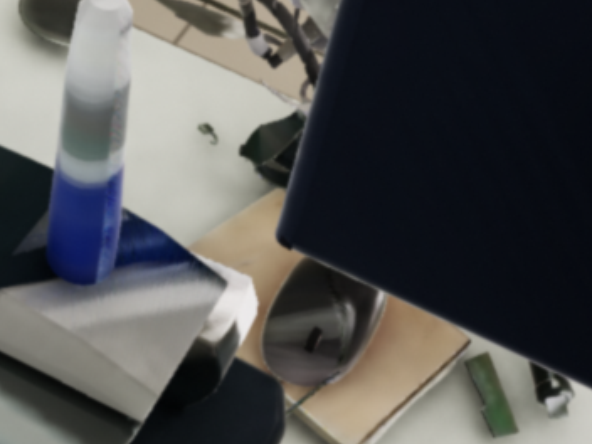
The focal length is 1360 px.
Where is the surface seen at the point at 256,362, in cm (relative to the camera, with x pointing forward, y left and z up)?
(75.6, 2.2, -7.8)

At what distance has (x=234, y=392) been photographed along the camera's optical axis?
56.8 centimetres

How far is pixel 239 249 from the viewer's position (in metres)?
0.808

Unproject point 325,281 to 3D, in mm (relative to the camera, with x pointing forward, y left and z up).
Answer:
(764, -17, -33)

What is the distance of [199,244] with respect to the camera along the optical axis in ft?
2.637

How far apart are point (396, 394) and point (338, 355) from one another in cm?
4.3

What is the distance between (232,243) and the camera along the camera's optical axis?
31.91 inches

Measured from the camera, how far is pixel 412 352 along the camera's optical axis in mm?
785

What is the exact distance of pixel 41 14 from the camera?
92.0cm

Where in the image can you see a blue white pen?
[98, 120]

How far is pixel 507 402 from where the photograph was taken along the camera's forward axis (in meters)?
0.784

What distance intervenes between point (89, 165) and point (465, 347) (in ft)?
1.482

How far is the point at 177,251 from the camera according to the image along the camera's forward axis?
0.453 metres

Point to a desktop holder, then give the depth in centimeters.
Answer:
[103,338], 42.3 centimeters
